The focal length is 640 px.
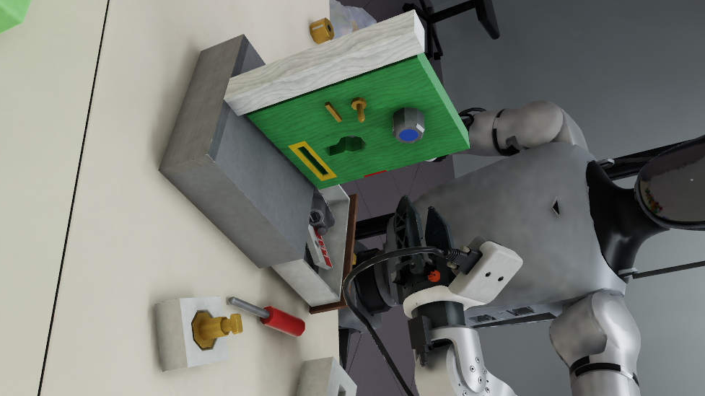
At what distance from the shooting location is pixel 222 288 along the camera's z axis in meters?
0.56

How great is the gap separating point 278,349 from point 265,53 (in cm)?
33.9

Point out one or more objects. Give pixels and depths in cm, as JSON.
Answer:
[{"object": "grey box", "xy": [239, 161], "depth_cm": 54.0}, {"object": "lettered rectangular block", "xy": [316, 240], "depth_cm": 68.6}, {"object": "gold faceted cylinder", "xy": [326, 29], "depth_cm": 86.8}, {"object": "dark grey faceted cylinder", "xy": [408, 125], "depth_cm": 53.8}]

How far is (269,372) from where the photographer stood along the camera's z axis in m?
0.59

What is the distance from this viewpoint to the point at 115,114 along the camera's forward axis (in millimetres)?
490

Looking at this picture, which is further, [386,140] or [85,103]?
[386,140]

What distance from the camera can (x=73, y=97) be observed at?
455mm

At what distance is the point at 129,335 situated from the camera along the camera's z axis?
17.71 inches

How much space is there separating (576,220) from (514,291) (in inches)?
4.38

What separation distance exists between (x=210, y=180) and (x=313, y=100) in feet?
0.36

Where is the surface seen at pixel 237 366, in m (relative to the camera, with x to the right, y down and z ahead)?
(-0.099, 0.145, 0.554)

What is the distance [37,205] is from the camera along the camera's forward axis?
1.329 ft

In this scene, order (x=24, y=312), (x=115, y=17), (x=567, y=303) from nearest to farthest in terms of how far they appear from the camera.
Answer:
1. (x=24, y=312)
2. (x=115, y=17)
3. (x=567, y=303)

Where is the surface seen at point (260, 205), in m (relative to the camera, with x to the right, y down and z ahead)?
(-0.079, 0.007, 0.553)

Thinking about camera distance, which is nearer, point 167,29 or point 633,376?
point 167,29

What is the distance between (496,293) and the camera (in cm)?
58.2

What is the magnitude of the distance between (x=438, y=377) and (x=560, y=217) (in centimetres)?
30.1

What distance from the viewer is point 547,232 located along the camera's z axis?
75.6cm
